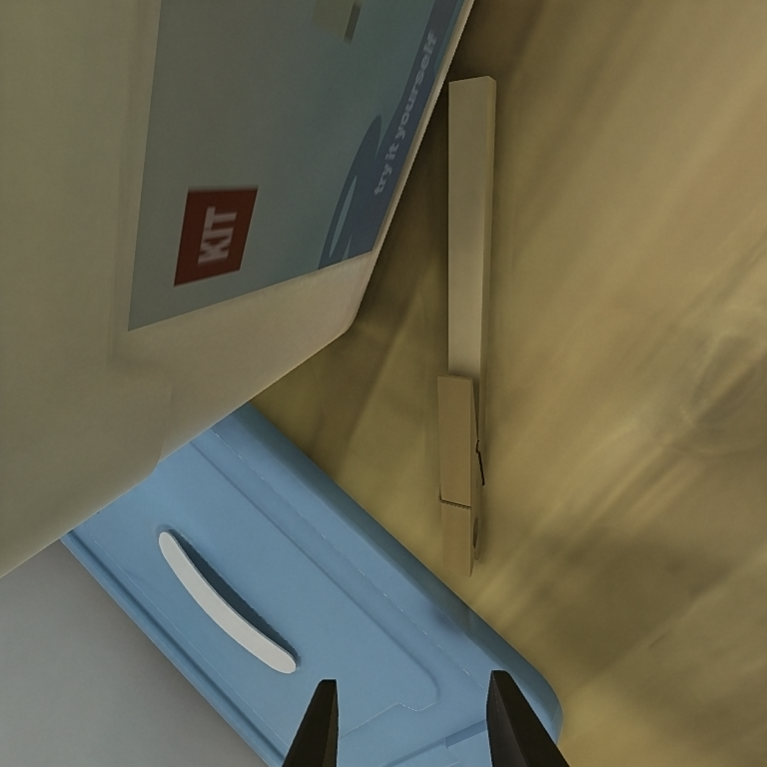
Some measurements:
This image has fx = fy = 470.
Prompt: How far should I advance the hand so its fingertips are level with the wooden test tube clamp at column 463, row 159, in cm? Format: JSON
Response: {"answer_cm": 9.6}

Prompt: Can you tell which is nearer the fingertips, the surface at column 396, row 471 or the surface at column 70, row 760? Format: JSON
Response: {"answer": "surface at column 396, row 471"}

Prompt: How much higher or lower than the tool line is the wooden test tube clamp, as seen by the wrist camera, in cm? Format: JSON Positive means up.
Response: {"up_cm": 10.0}

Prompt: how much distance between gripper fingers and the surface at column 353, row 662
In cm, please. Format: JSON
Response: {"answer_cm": 18.3}

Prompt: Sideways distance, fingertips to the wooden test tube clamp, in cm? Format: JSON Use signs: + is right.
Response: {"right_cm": 1.8}

